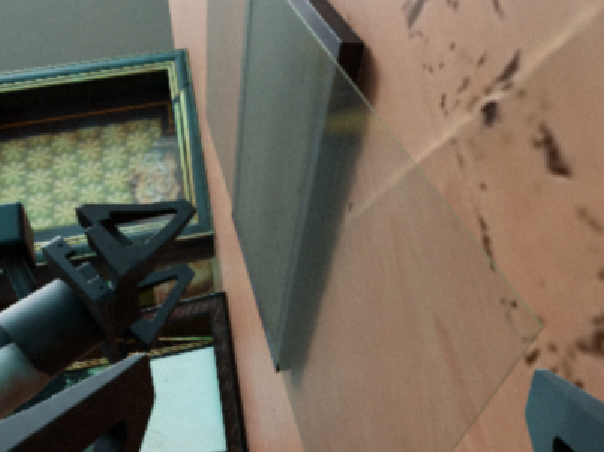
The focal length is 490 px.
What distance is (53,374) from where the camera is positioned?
0.34 m

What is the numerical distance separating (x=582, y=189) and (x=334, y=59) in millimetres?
182

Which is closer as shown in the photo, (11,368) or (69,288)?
(11,368)

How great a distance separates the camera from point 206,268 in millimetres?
1091

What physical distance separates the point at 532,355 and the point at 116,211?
285 mm

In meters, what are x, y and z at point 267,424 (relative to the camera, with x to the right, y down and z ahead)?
(-0.046, 0.271, 0.672)

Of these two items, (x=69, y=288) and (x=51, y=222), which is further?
(x=51, y=222)

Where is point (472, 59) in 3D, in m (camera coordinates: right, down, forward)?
(0.072, -0.070, 0.200)

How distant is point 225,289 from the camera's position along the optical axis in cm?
93.4

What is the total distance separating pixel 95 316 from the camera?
34.4 cm

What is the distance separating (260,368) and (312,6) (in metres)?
0.51

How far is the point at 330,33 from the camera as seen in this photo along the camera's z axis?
0.30 metres

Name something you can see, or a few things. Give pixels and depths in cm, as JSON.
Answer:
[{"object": "clear glass sheet", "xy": [270, 80], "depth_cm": 43.0}, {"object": "clear glass pane", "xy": [426, 340], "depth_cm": 21.9}]

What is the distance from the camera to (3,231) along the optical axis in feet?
1.23

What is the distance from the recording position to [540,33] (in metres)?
0.17

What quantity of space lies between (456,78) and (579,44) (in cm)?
6.5

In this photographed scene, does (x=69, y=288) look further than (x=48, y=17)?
No

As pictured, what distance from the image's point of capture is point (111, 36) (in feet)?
4.72
